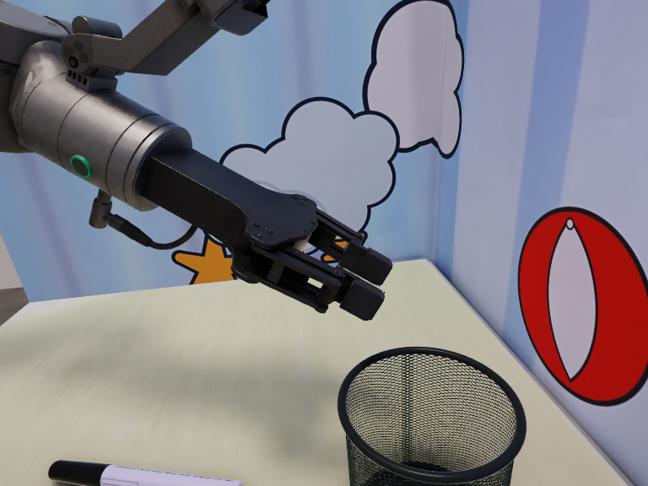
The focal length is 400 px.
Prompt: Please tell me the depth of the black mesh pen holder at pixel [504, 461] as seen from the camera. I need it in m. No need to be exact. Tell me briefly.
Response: Somewhere near 0.17 m.

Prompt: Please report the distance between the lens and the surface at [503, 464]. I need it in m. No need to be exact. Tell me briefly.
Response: About 0.17 m from the camera.

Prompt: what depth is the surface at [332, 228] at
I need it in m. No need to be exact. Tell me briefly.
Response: Estimated at 0.26 m.

